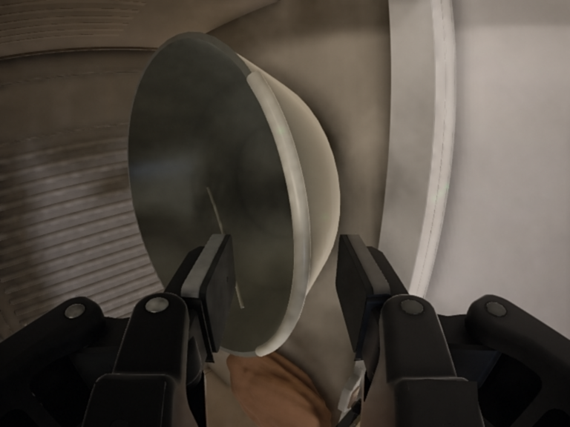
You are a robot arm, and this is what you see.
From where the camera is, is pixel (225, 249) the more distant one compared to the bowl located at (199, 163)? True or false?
False

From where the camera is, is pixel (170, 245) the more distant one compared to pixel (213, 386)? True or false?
False

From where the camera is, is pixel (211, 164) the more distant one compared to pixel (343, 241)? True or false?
True

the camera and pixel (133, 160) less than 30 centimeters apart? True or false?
True

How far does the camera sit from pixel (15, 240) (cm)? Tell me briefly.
Relative to the camera, pixel (15, 240) sits at a depth of 17.4 centimeters.

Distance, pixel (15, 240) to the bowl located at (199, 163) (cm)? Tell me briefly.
distance from pixel (15, 240) to the bowl located at (199, 163) is roughly 20.2 centimeters

